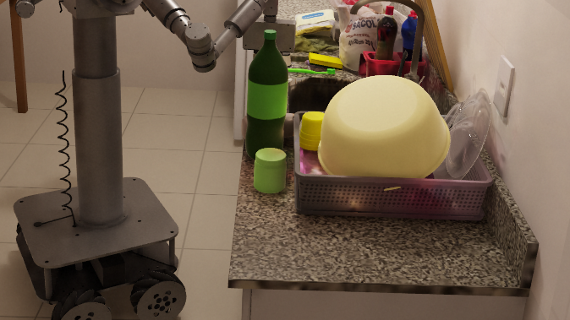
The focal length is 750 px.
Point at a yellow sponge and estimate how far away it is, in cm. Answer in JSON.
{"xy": [329, 62], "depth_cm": 251.0}
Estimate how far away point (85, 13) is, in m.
2.277
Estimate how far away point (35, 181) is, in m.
3.485
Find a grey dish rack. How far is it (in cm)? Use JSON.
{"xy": [306, 187], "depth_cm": 161.2}
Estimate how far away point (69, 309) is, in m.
2.379
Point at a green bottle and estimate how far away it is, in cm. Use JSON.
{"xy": [269, 117], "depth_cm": 180.2}
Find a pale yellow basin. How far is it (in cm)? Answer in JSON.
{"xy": [353, 135], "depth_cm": 161.5}
